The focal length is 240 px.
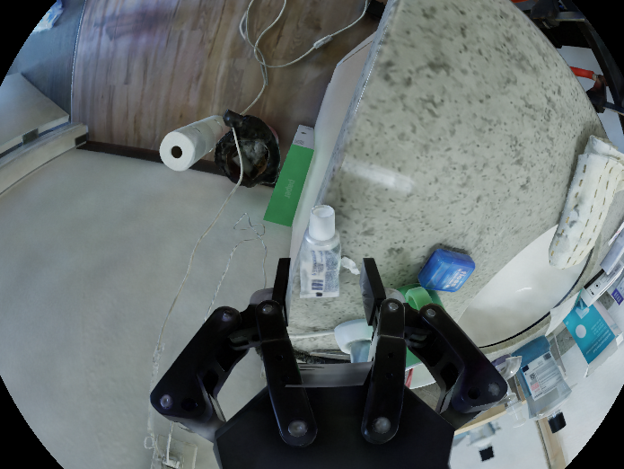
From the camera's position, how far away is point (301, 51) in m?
0.730

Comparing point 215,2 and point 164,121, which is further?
point 164,121

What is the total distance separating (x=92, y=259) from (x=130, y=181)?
42.7 centimetres

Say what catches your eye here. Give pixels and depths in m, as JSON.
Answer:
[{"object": "blue mouthwash bottle", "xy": [544, 367], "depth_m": 0.310}, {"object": "cream dashed cloth", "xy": [572, 252], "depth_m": 0.159}, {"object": "blue floss case", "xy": [459, 269], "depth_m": 0.187}, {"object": "small squeezable container", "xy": [313, 261], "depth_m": 0.183}]

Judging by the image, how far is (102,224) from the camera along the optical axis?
0.506m

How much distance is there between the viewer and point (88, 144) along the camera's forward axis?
0.840 meters

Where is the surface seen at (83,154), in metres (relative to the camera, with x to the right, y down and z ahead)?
(-1.150, -0.391, 0.750)

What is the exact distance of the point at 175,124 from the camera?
875mm

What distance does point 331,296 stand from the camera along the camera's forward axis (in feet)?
0.733

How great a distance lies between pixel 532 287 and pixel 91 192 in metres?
1.391

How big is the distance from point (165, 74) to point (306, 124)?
68.8 cm

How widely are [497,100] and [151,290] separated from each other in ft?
2.019

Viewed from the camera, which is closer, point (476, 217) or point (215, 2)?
point (476, 217)

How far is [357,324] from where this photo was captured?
24.3 centimetres

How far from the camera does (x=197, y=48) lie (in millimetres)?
689

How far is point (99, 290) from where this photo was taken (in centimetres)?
36.4

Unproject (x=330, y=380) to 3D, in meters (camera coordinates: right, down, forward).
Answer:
(0.006, 0.050, 0.071)

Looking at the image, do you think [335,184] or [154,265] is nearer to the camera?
[335,184]
